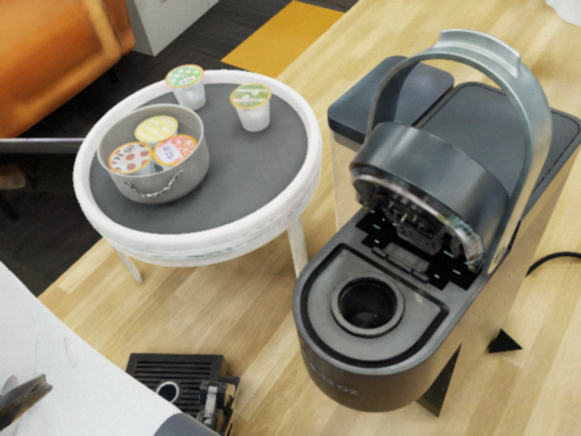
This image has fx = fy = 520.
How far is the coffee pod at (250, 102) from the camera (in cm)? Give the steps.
Physical size: about 6.0 cm
Edges: (250, 82), (250, 131)
Size in pixels = 131 - 82 = 49 px
Depth = focal length * physical size / size in pixels = 520 * 6.0 / 49 = 63.7 cm
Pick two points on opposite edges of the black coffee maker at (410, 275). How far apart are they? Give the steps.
Physical size: about 27.5 cm
Edges: (353, 409), (510, 45)
Size in pixels = sqrt((510 - 353)^2 + (409 - 45)^2) = 396 px
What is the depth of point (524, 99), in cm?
30.5
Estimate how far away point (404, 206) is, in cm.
34.9
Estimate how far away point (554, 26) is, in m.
1.049
